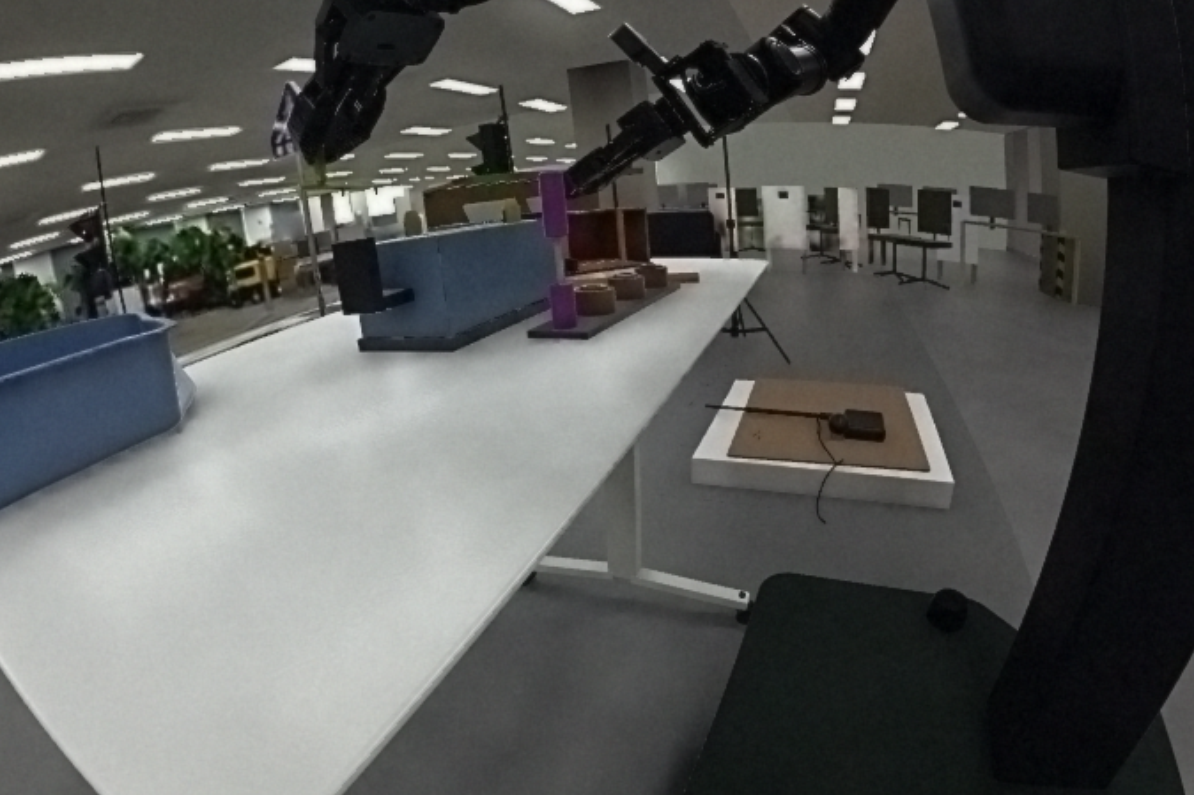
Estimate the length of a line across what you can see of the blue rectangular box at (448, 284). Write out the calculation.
True size ~ 9.3 cm
Opposite edges: (440, 230), (456, 334)
Size in pixels = sqrt((456 - 440)**2 + (334 - 230)**2) = 105 px
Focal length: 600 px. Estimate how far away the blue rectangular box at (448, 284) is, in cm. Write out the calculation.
Depth = focal length * true size / size in pixels = 600 * 9.3 / 105 = 53.1 cm
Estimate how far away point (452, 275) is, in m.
0.505
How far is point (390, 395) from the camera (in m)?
0.421
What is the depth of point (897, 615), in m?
0.772
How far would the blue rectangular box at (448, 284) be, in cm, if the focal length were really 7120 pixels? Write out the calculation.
Depth = focal length * true size / size in pixels = 7120 * 9.3 / 105 = 630.6 cm
